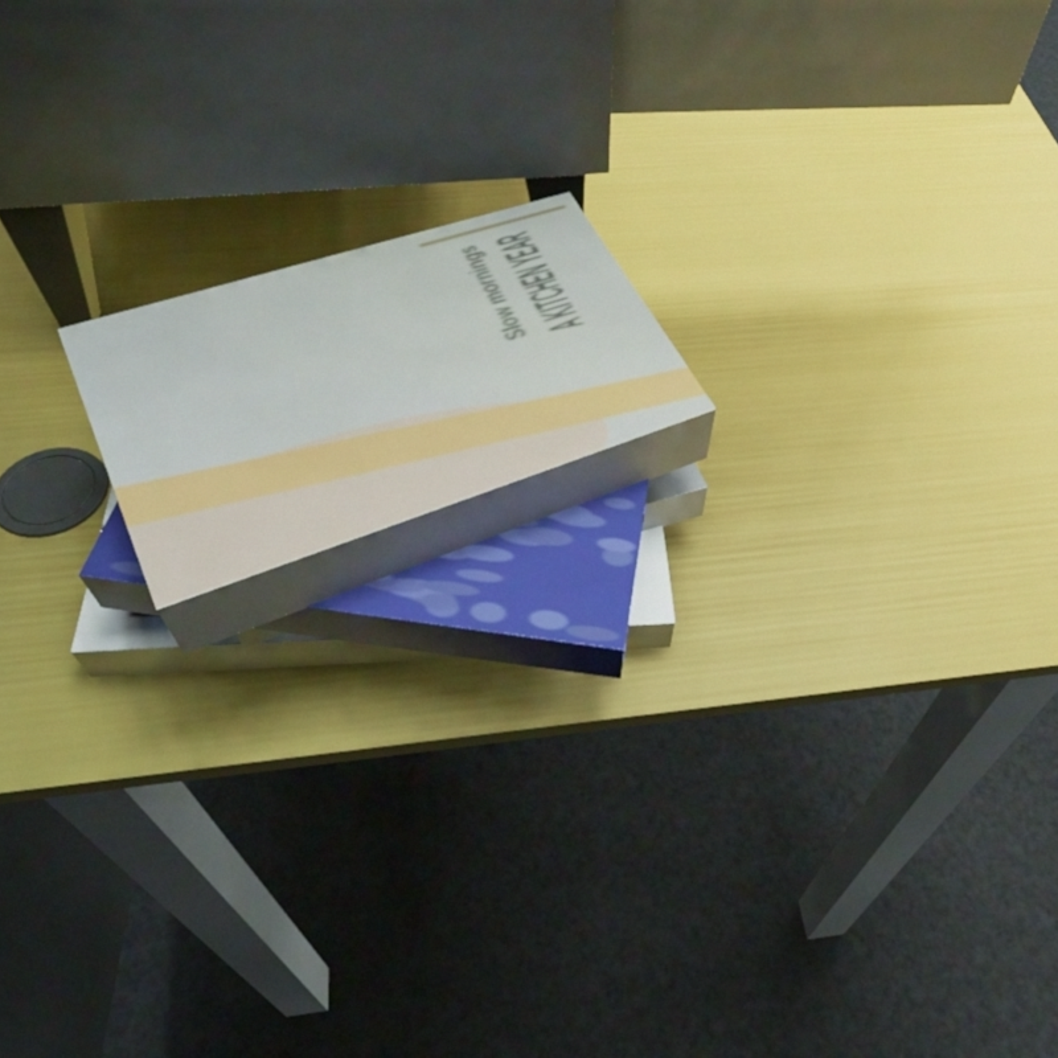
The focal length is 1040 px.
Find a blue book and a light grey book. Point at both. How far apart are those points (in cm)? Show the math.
Blue book: pixel (561, 614), depth ~ 39.9 cm
Light grey book: pixel (552, 380), depth ~ 42.8 cm
Offset across the image ~ 9.4 cm
Depth offset = 42.8 - 39.9 = 2.9 cm
Distance = sqrt(offset across the image**2 + depth offset**2) = sqrt(9.4**2 + 2.9**2) = 9.8 cm
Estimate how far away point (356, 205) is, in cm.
63.1
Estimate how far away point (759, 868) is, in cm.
114.6
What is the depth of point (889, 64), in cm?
50.6
